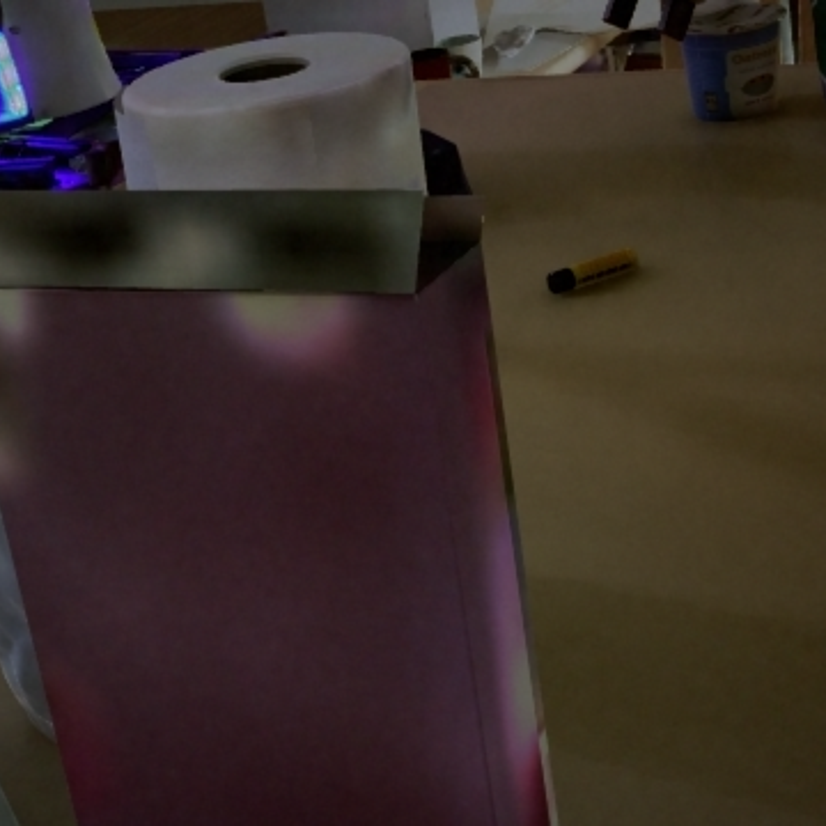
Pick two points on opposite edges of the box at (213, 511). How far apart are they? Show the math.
True size ≈ 19.3 cm
Endpoints: (6, 536), (511, 477)
Size in the image = √((511 - 6)² + (536 - 477)²) = 508 px
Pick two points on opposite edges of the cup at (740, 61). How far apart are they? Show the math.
True size ≈ 7.8 cm
Endpoints: (684, 61), (777, 61)
Size in the image = 777 - 684 = 93 px
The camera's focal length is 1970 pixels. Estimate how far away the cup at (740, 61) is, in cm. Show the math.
Distance = focal length · true size / size in the image = 1970 · 7.8 / 93 = 165.2 cm
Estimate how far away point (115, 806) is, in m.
0.778
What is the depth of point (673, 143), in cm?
167.2
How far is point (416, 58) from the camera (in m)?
3.092
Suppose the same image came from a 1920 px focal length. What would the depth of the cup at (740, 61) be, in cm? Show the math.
Distance = focal length · true size / size in the image = 1920 · 7.8 / 93 = 161.0 cm
